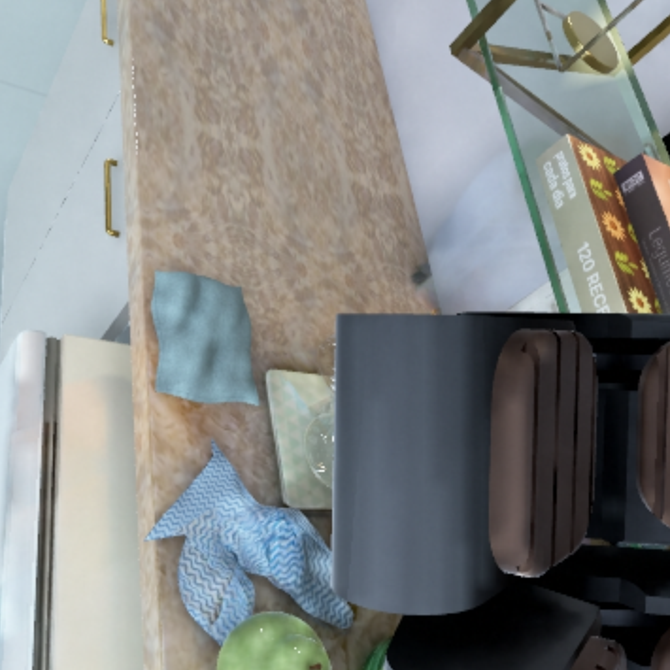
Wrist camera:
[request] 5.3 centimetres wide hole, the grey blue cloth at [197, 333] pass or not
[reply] No
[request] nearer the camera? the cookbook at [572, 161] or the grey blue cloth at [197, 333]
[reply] the cookbook
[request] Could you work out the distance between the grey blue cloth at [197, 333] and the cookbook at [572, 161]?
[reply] Straight line: 40.7 centimetres.
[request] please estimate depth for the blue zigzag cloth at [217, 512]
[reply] It's about 72.5 centimetres away.
